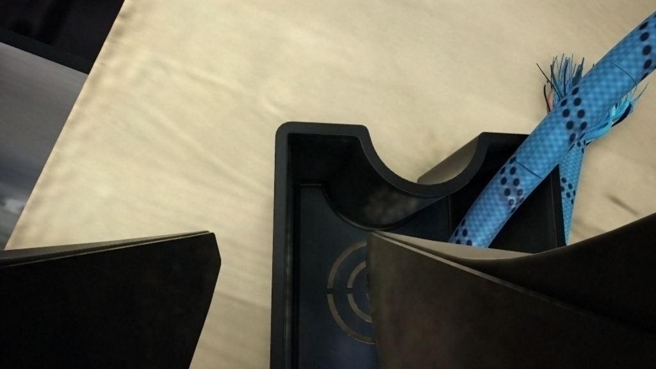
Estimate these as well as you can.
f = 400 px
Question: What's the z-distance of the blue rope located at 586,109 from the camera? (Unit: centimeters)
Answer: The estimated depth of the blue rope located at 586,109 from the camera is 11.8 centimeters.

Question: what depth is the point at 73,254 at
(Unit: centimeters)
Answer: Measured from the camera, the point at 73,254 is 4.8 centimeters away.

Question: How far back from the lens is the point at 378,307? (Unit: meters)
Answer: Measured from the camera, the point at 378,307 is 0.083 meters away.

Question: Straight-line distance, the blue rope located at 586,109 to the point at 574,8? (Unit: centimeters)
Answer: In the real scene, the blue rope located at 586,109 and the point at 574,8 are separated by 13.7 centimeters, point to point.

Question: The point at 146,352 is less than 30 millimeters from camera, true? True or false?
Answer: false

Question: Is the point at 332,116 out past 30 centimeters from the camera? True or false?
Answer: false

